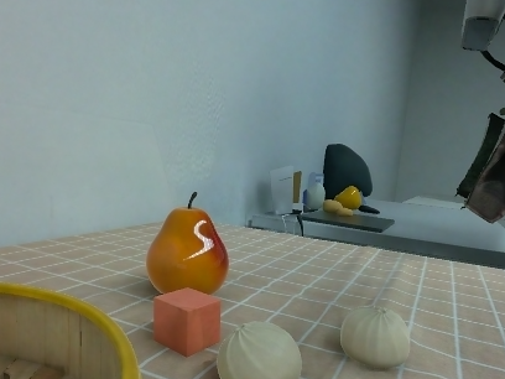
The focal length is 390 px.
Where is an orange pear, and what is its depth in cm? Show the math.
Pixel: (181, 261)
Edge pixels: (147, 272), (219, 235)
Span in pixels = √((219 - 147)² + (272 - 235)²) = 81 px
Real span ≈ 7.6 cm
Distance from the camera = focal length · real span / span in pixels = 390 · 7.6 / 81 = 36.6 cm
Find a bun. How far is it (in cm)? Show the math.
Pixel: (368, 331)
Edge pixels: (340, 336), (409, 336)
Span in pixels = 409 - 340 = 69 px
Real span ≈ 4.9 cm
Distance from the camera = focal length · real span / span in pixels = 390 · 4.9 / 69 = 27.7 cm
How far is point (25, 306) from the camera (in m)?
0.20
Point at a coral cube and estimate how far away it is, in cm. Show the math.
Pixel: (193, 332)
Edge pixels: (153, 322), (220, 322)
Span in pixels = 220 - 153 = 67 px
Real span ≈ 4.9 cm
Distance from the camera = focal length · real span / span in pixels = 390 · 4.9 / 67 = 28.5 cm
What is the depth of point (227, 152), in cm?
101.2
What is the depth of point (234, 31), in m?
0.96
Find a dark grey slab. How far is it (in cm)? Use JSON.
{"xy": [333, 218], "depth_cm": 114.3}
